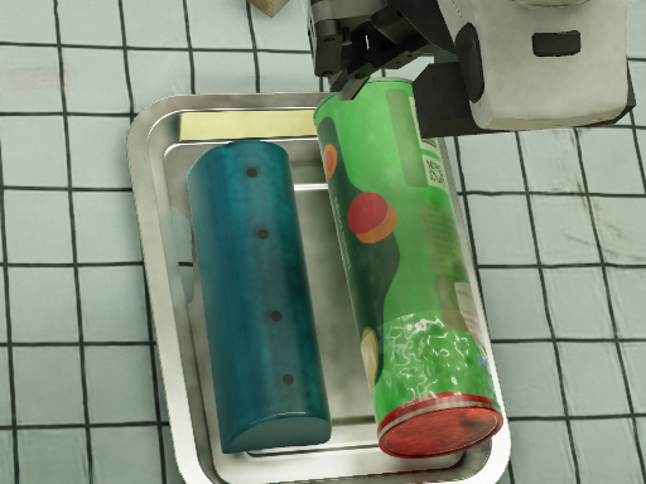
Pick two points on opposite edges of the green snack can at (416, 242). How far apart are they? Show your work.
True span ≈ 6.4 cm
Endpoints: (341, 259), (458, 234)
Apparent span = √((458 − 341)² + (259 − 234)²) = 120 px
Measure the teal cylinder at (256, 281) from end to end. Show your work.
True span ≈ 17.0 cm
Endpoints: (238, 141), (278, 447)
Apparent span = √((278 − 238)² + (447 − 141)²) = 309 px
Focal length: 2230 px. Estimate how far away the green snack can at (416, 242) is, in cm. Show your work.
Depth = focal length × true span ÷ apparent span = 2230 × 6.4 ÷ 120 = 118.9 cm
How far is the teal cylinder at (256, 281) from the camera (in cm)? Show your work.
Depth = focal length × true span ÷ apparent span = 2230 × 17.0 ÷ 309 = 122.7 cm
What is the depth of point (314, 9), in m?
1.00
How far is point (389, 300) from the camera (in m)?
1.17
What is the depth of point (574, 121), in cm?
92.4
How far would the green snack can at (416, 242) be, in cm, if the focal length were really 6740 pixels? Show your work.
Depth = focal length × true span ÷ apparent span = 6740 × 6.4 ÷ 120 = 359.5 cm
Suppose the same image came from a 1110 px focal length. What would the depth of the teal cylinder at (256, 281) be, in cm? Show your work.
Depth = focal length × true span ÷ apparent span = 1110 × 17.0 ÷ 309 = 61.1 cm
